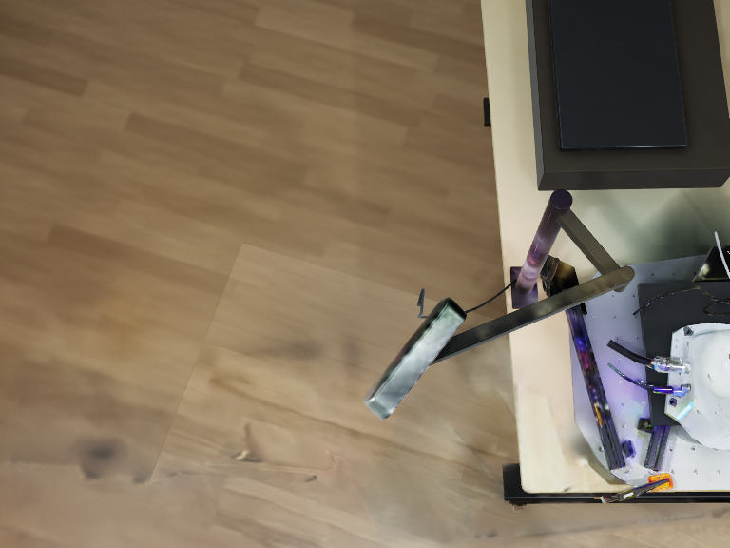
From where the camera sits, does the laptop near (624, 103) lie nearer than point (312, 378)?
a) No
b) Yes
Answer:
b) Yes
Does the camera see point (688, 540) at a greater distance than point (624, 159)?
a) No
b) Yes
Answer:
b) Yes
Figure out whether point (83, 405) or point (536, 19) is nearer the camera.
a) point (536, 19)
b) point (83, 405)
Answer:
a) point (536, 19)
